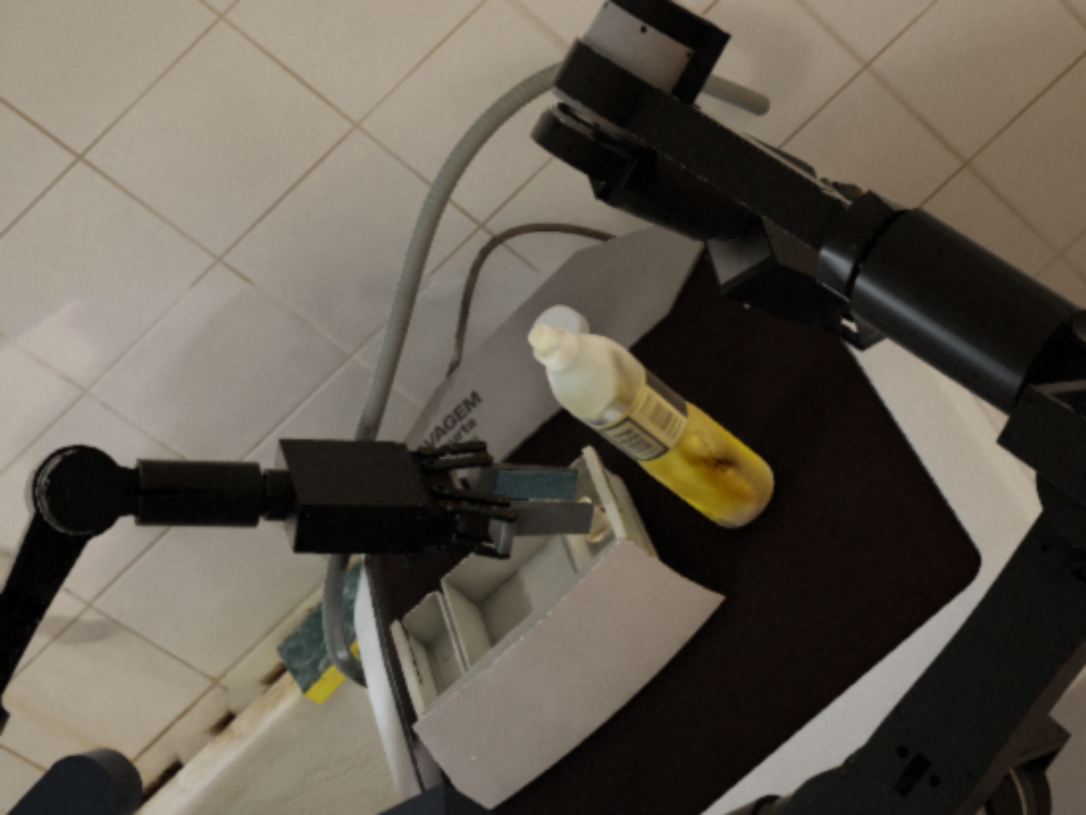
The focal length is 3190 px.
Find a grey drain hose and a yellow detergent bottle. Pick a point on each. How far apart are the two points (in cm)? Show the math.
Grey drain hose: at (410, 295), depth ~ 245.9 cm
Yellow detergent bottle: at (724, 489), depth ~ 224.1 cm
Offset in the image plane ~ 27.7 cm
Depth offset = 245.9 - 224.1 = 21.8 cm
Total distance = sqrt(offset in the image plane**2 + depth offset**2) = sqrt(27.7**2 + 21.8**2) = 35.2 cm
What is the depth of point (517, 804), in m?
2.283
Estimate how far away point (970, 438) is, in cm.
221.6
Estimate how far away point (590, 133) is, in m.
1.688
